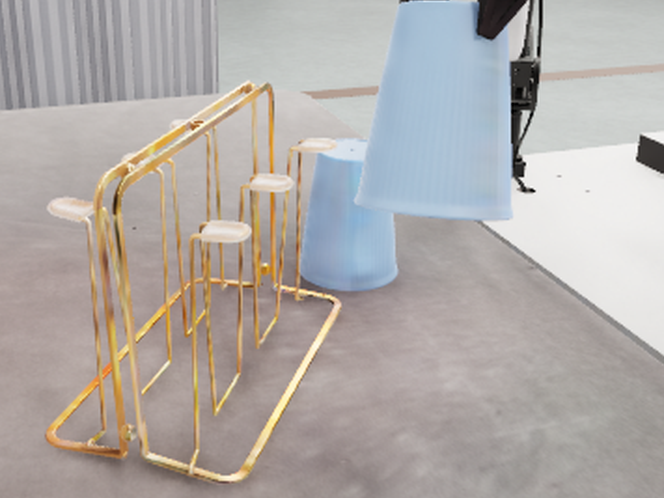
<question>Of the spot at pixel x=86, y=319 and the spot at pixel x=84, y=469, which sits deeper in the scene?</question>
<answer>the spot at pixel x=86, y=319</answer>
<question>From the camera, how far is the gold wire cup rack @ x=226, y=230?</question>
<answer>45.6 cm</answer>
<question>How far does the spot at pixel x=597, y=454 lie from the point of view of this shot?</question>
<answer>53.3 cm</answer>
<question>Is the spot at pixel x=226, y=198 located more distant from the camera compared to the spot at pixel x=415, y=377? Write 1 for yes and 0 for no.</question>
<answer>1</answer>
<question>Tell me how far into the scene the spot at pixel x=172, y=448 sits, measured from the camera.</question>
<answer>51.6 cm</answer>
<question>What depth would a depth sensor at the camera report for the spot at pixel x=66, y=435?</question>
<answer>52.2 cm</answer>
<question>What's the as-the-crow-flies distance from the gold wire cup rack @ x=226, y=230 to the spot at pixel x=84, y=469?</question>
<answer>16.6 cm</answer>
